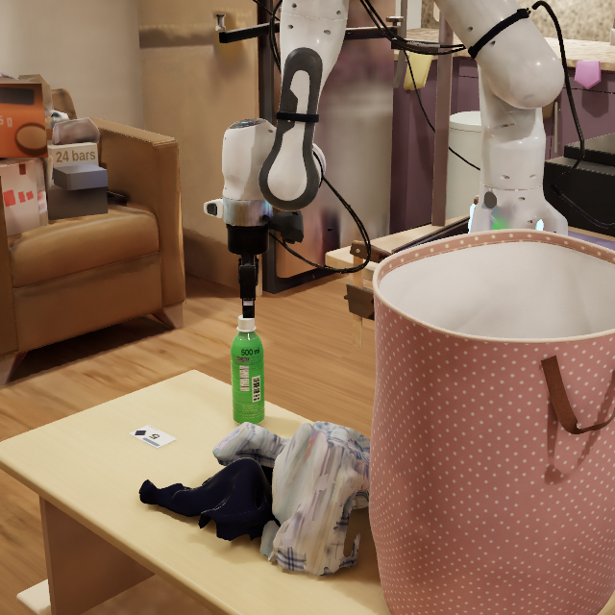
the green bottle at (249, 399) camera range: 1.92 m.
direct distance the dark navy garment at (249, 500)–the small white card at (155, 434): 0.41 m.
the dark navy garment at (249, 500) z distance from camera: 1.56 m.
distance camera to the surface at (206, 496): 1.61 m.
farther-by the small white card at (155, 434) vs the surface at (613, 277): 0.49 m.
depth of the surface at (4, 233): 3.05 m.
